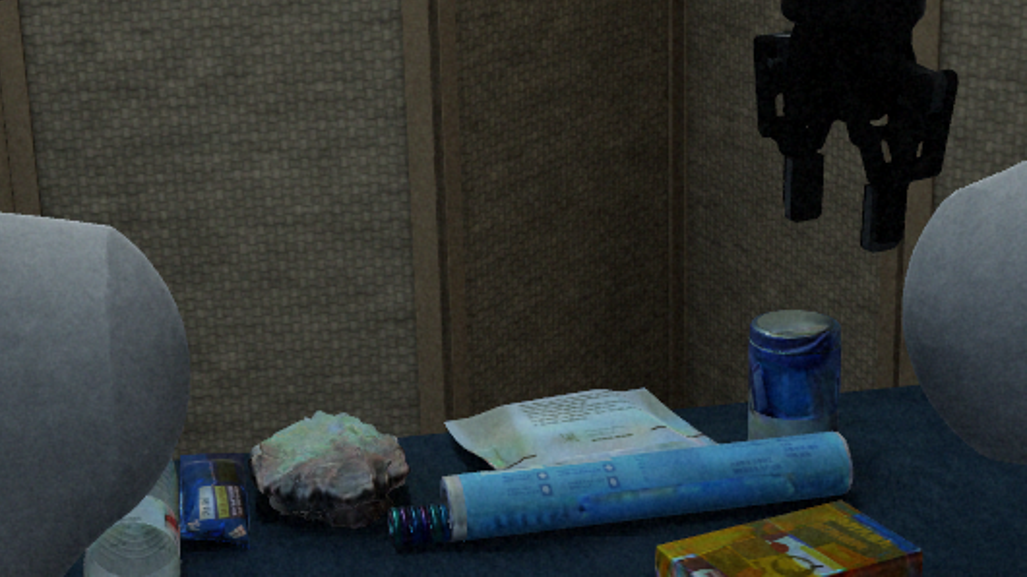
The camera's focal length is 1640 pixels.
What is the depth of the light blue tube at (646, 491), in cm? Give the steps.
True size ≈ 4.7 cm
Endpoints: (642, 453), (650, 518)
Size in pixels = √((650 - 642)² + (518 - 453)²) = 65 px
Distance from the camera = focal length · true size / size in pixels = 1640 · 4.7 / 65 = 118.6 cm
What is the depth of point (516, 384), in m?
1.948
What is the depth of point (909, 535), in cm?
114.4
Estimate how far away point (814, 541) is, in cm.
107.9
